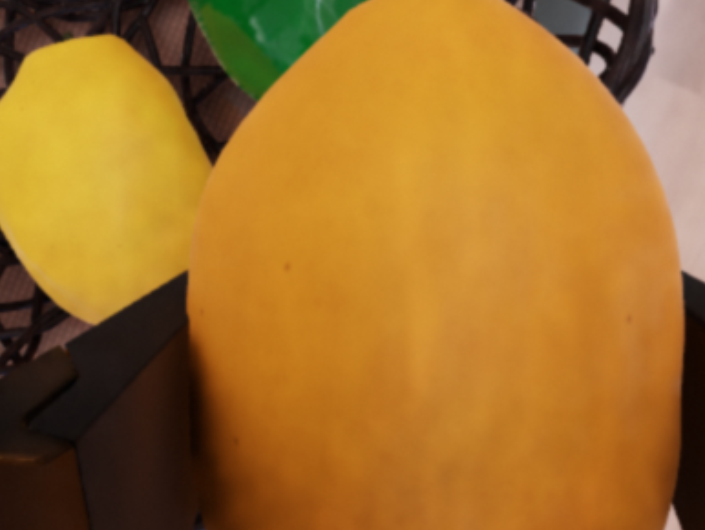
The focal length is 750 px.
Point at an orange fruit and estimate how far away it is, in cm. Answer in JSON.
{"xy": [342, 284], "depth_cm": 6.3}
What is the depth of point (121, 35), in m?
0.268
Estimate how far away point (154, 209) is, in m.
0.204
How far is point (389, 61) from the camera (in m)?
0.070
